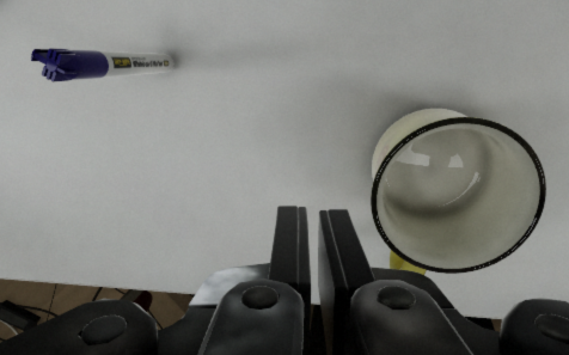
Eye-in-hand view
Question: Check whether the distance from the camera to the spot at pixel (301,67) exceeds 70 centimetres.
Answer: Nope

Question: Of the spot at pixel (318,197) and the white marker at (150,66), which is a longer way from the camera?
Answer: The spot at pixel (318,197)

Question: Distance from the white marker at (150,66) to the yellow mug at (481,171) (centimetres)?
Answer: 25.5 centimetres

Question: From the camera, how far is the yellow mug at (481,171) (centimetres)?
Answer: 29.7 centimetres

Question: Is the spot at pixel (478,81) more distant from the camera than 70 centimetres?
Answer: Nope

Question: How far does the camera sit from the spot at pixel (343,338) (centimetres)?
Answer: 6.5 centimetres

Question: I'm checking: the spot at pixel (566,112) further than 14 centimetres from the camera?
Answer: Yep

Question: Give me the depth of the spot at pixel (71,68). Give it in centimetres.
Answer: 20.5 centimetres

